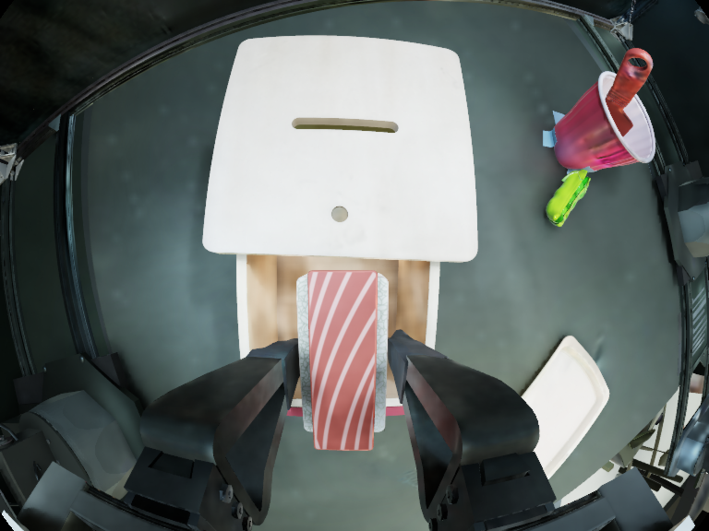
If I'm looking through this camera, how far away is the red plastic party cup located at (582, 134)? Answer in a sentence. From the viewpoint of this photo, the red plastic party cup located at (582, 134) is 21.9 centimetres away.
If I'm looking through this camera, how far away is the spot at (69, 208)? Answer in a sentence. From the viewpoint of this photo, the spot at (69, 208) is 23.5 centimetres away.
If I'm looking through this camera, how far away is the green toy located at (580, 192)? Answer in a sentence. From the viewpoint of this photo, the green toy located at (580, 192) is 25.0 centimetres away.
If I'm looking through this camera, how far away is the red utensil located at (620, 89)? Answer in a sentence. From the viewpoint of this photo, the red utensil located at (620, 89) is 14.5 centimetres away.
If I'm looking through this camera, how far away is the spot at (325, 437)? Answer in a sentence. From the viewpoint of this photo, the spot at (325, 437) is 10.5 centimetres away.
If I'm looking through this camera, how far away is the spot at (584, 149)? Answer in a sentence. From the viewpoint of this photo, the spot at (584, 149) is 22.8 centimetres away.
